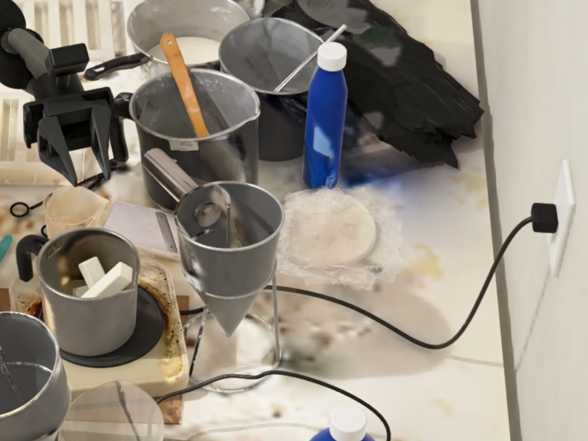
Need depth of the blue bottle at [322, 148] from the camera.
Answer: 220 centimetres.
What is the depth value of the spot at [192, 221]?
Answer: 192 centimetres.
Need depth of the spot at [404, 124] from the camera.
Answer: 235 centimetres.
Where along the depth axis is the spot at [202, 59], counting from the camera?
Answer: 245 centimetres.
Compare the spot at [46, 27] with the spot at [553, 33]: which one is closer to the camera?
Answer: The spot at [553, 33].
Please report the distance between the lens and the spot at [538, 16].
Answer: 205 centimetres.
What's the depth to the spot at [174, 58]?
Answer: 220 centimetres.
